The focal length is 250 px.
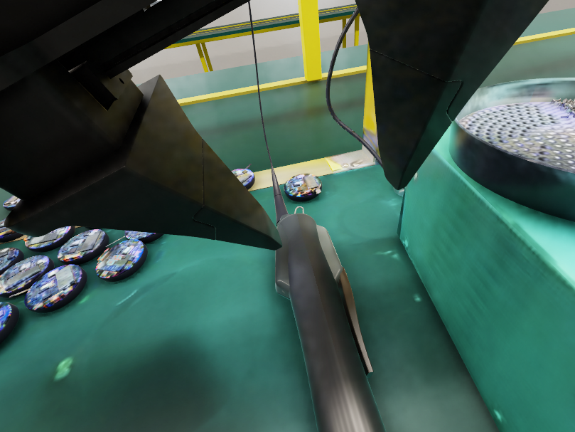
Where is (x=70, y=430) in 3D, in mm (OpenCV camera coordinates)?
(-129, 128, 156)

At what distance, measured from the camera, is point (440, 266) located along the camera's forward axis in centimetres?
15.5

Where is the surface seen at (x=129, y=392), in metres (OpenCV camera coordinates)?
(-0.101, 0.114, 0.167)

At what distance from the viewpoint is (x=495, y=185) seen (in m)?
0.107

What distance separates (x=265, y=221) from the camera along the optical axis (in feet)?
0.332

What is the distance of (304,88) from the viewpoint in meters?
0.658

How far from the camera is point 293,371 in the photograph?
15.9 centimetres

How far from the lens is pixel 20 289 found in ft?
0.792

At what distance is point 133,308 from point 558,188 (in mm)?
274

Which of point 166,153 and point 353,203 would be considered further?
point 353,203

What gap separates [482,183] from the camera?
113 millimetres

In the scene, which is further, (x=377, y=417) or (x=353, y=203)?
(x=353, y=203)

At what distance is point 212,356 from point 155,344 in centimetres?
4.7

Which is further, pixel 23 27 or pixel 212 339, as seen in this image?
pixel 212 339

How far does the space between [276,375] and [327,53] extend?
3.571ft

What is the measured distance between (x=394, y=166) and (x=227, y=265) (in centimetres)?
18.2

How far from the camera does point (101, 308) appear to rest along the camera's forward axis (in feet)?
0.725

